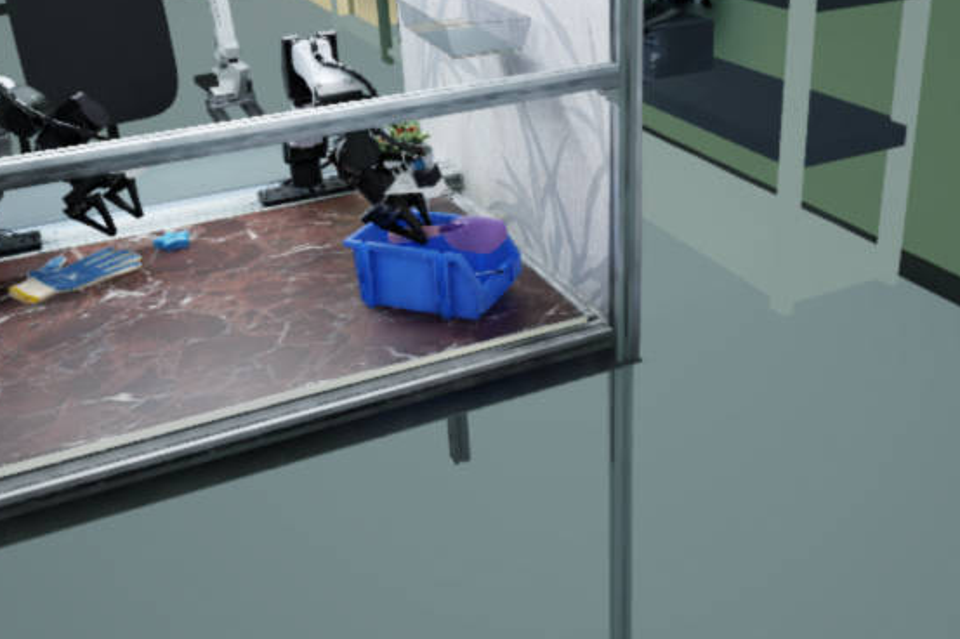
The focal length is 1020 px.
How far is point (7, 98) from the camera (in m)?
1.709
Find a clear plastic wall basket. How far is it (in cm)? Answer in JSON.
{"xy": [464, 16], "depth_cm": 196.5}
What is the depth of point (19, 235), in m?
1.860
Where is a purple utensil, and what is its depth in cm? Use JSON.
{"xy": [462, 233], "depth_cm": 157.9}
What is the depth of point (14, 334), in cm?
158.1
